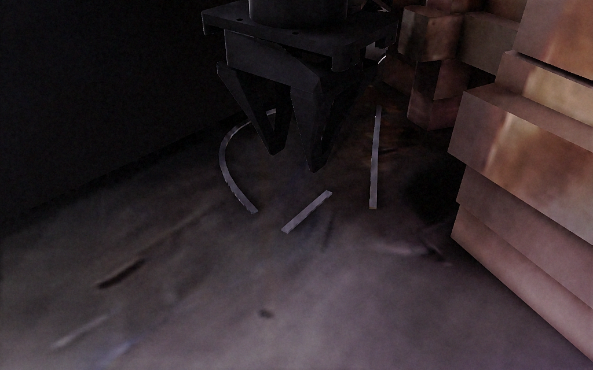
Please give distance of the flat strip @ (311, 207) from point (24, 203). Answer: around 0.205m
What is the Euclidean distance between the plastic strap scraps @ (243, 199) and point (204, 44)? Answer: around 0.130m
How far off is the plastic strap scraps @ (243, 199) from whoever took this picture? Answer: around 0.362m
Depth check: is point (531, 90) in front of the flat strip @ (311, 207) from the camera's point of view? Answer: yes
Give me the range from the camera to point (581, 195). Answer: around 0.202m
